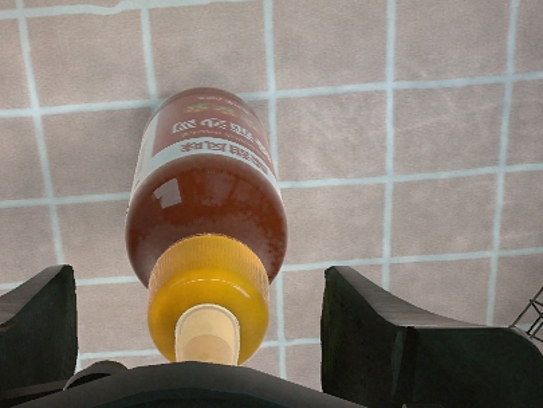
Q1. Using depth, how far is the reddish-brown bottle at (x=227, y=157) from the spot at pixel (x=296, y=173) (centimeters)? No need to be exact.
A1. 10 cm

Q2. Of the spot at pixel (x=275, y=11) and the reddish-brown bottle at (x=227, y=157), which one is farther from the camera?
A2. the spot at pixel (x=275, y=11)

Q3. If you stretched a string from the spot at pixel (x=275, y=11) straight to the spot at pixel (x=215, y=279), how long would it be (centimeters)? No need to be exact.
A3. 15 cm

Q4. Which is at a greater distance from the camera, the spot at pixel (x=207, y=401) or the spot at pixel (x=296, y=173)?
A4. the spot at pixel (x=296, y=173)

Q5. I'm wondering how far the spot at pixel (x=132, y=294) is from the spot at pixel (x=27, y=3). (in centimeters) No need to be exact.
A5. 13 cm

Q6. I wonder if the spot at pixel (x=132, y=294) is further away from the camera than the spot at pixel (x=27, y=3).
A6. yes

